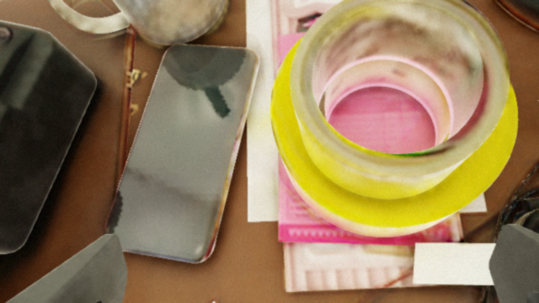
Question: Is the black smartphone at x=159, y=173 less than 30 cm from where the fingers end? Return a boolean.
Answer: true

Question: Which direction, left or right, aligns the end effector with the white paper offcut?
Answer: right

Question: What is the lateral distance, with direction, from the gripper tips to the surface at x=486, y=82? Round it.
Answer: right by 8 cm

Question: Is the clear tape roll at x=461, y=71 within a radius of 7 cm around the gripper fingertips? Return a boolean.
Answer: false

Question: What's the approach-axis offset to the surface at x=401, y=192 from the fingertips? Round it.
Answer: 9 cm

Question: Is the pointing axis of your fingers within 3 cm of the surface at x=401, y=192? Return a boolean.
Answer: false

Question: the depth at the white paper offcut? Round it.
Answer: 23 cm

